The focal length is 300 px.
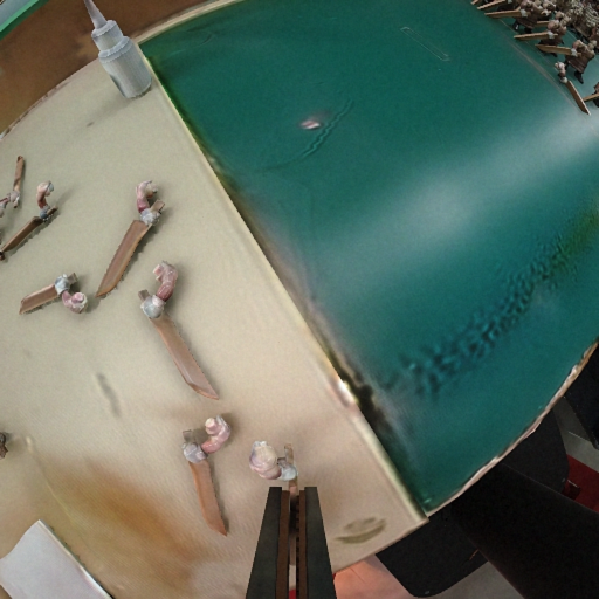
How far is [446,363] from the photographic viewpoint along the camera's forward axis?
12.7 centimetres

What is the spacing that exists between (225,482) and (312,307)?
92 mm

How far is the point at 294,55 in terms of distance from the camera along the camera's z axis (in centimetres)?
15.7

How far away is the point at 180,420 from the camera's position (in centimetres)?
12.2

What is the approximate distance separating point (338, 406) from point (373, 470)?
0.120 ft

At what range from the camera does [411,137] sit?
145 mm

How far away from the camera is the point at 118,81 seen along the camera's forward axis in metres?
0.13

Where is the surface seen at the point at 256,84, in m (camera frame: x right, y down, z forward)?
(-0.027, -0.134, 0.152)

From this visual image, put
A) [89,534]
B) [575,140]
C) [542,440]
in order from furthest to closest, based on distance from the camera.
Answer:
1. [542,440]
2. [575,140]
3. [89,534]

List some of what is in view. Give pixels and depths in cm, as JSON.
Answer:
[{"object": "white glue bottle", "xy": [133, 84], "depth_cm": 14.0}]

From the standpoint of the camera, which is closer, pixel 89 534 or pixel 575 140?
pixel 89 534

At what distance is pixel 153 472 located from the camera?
118mm

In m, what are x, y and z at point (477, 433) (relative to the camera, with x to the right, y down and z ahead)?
(0.090, 0.068, 0.121)

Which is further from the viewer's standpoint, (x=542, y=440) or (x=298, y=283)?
(x=542, y=440)

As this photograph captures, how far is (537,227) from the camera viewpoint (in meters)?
0.14

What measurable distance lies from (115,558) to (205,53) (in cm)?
34.6

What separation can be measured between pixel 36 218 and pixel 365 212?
0.20 meters

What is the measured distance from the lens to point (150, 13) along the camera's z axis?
152mm
